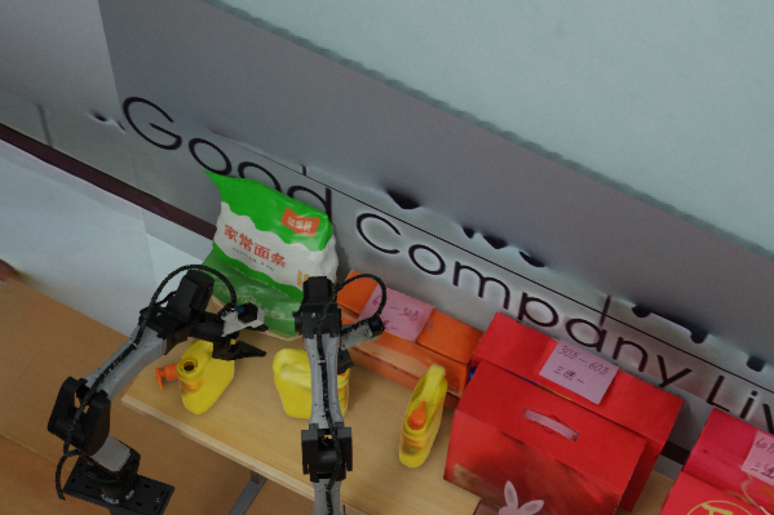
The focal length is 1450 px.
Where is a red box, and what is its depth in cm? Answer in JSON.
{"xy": [582, 473], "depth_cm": 273.6}
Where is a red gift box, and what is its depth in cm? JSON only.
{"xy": [710, 457], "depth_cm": 277.6}
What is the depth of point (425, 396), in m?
2.937
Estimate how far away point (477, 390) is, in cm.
279.3
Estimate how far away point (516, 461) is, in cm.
283.0
